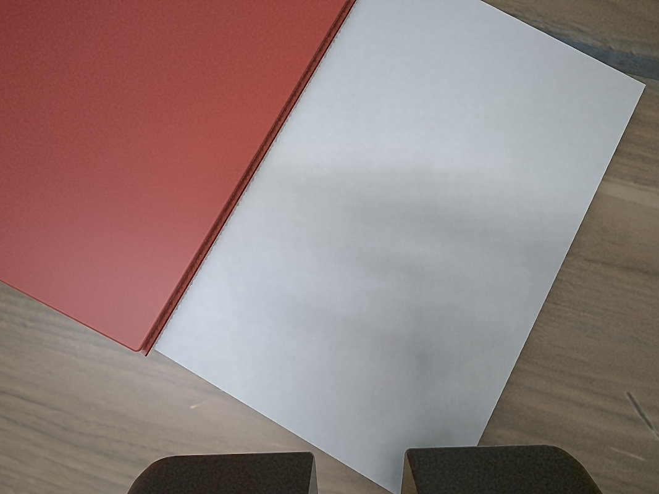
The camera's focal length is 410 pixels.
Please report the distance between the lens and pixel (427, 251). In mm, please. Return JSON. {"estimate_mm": 188}
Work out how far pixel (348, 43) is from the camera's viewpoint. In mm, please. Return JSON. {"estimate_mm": 203}
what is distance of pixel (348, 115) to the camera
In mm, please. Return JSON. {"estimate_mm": 198}
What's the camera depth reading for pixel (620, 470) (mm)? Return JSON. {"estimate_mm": 206}
